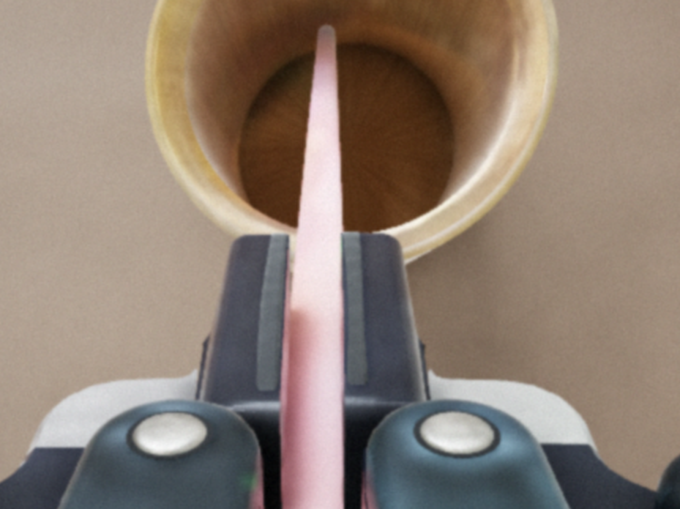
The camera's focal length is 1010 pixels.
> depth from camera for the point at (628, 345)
Around 32.5 centimeters.
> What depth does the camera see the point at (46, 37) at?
Around 32.9 centimeters.
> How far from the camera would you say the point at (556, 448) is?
Around 7.5 centimeters.
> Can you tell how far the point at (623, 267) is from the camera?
Around 32.6 centimeters.
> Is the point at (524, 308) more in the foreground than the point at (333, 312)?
No.
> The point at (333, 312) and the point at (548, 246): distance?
Around 22.5 centimeters.
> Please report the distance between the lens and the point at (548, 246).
Around 32.6 centimeters.
